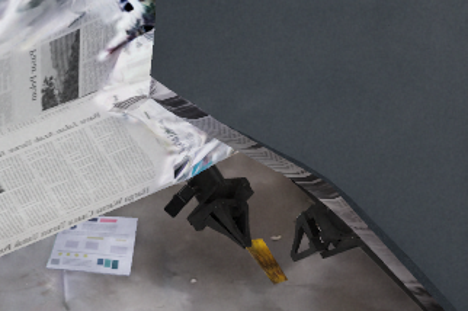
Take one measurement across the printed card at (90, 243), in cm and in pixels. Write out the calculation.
True span ≈ 13.8 cm
Edge pixels: (53, 240), (133, 247)
Apparent span = √((133 - 53)² + (247 - 240)²) = 80 px
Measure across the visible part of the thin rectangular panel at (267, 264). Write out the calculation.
True span ≈ 8.6 cm
Edge pixels: (251, 239), (280, 282)
Apparent span = √((280 - 251)² + (282 - 239)²) = 52 px
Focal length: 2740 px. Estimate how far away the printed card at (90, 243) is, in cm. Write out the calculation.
Distance from the camera = focal length · true span / apparent span = 2740 · 13.8 / 80 = 472.6 cm
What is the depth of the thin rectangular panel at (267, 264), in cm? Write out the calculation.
Distance from the camera = focal length · true span / apparent span = 2740 · 8.6 / 52 = 453.2 cm
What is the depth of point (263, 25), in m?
3.816
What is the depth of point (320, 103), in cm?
376.9
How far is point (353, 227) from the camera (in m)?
3.774
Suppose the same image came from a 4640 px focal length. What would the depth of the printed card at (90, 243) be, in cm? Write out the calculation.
Distance from the camera = focal length · true span / apparent span = 4640 · 13.8 / 80 = 800.4 cm
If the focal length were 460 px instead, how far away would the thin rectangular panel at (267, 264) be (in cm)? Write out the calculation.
Distance from the camera = focal length · true span / apparent span = 460 · 8.6 / 52 = 76.1 cm
